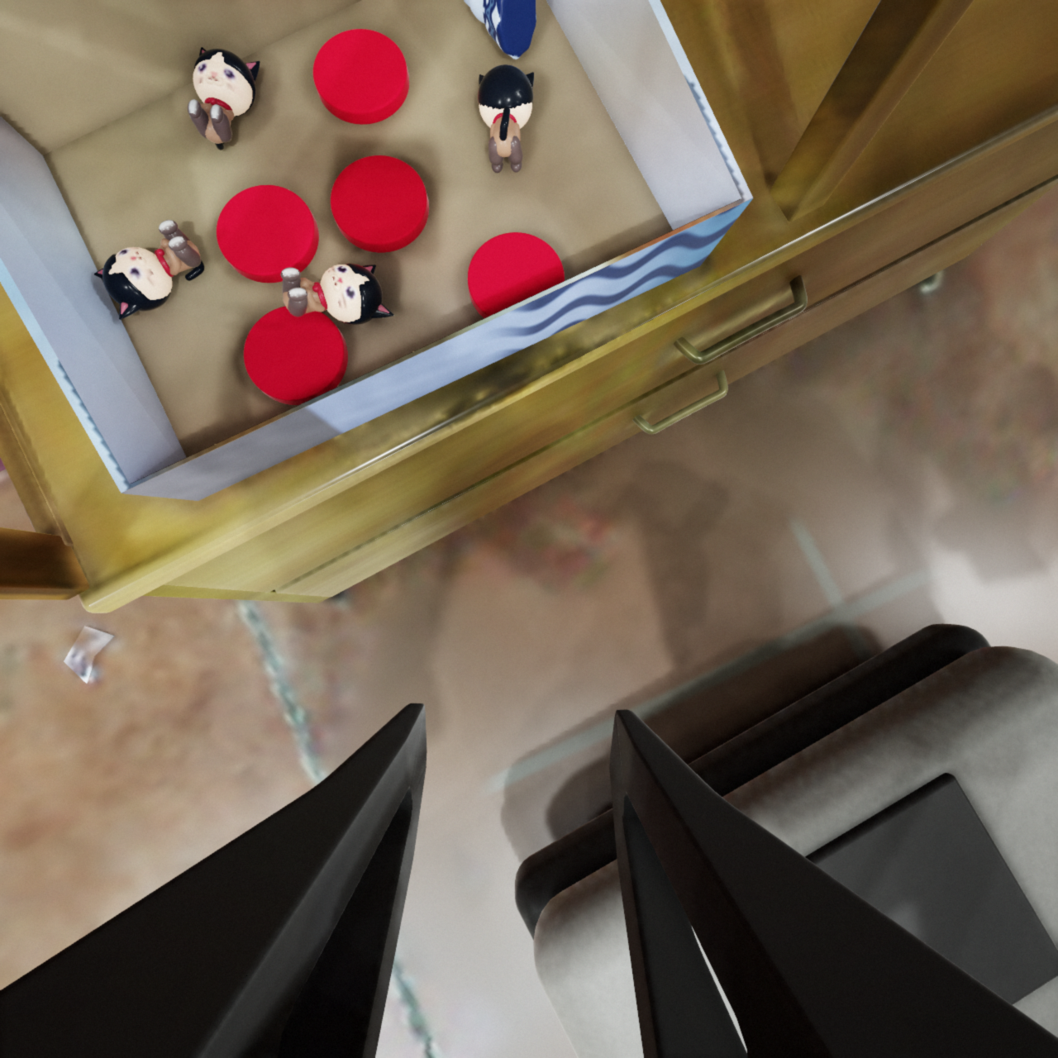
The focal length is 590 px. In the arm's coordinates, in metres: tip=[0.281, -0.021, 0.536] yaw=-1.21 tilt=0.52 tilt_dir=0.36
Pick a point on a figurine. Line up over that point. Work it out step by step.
Figurine: pixel (346, 285)
Going straight down, the gripper lands at: (518, 621)
Error right in the image: about -0.080 m
Error up in the image: about 0.156 m
Image right, in the arm's axes = (cos(yaw), sin(yaw)) = (cos(-1.21), sin(-1.21)) = (0.353, -0.936)
Image up, in the arm's axes = (-sin(yaw), cos(yaw)) = (0.936, 0.353)
Move = error right * image right + error up * image up = -0.080 * (0.353, -0.936) + 0.156 * (0.936, 0.353) = (0.118, 0.130) m
Goal = tip + move = (0.281, -0.021) + (0.118, 0.130) = (0.399, 0.109) m
Distance to move = sqrt(0.118^2 + 0.130^2) = 0.176 m
Lined up before moving (within 0.02 m)? 0.176 >= 0.02, so no
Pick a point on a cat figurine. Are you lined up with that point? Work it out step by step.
Cat figurine: pixel (510, 91)
Going straight down, the gripper lands at: (518, 621)
Error right in the image: about -0.014 m
Error up in the image: about 0.253 m
Image right, in the arm's axes = (cos(yaw), sin(yaw)) = (cos(-1.21), sin(-1.21)) = (0.353, -0.936)
Image up, in the arm's axes = (-sin(yaw), cos(yaw)) = (0.936, 0.353)
Move = error right * image right + error up * image up = -0.014 * (0.353, -0.936) + 0.253 * (0.936, 0.353) = (0.232, 0.102) m
Goal = tip + move = (0.281, -0.021) + (0.232, 0.102) = (0.513, 0.081) m
Distance to move = sqrt(0.232^2 + 0.102^2) = 0.253 m
Lined up (within 0.02 m)? 0.253 >= 0.02, so no
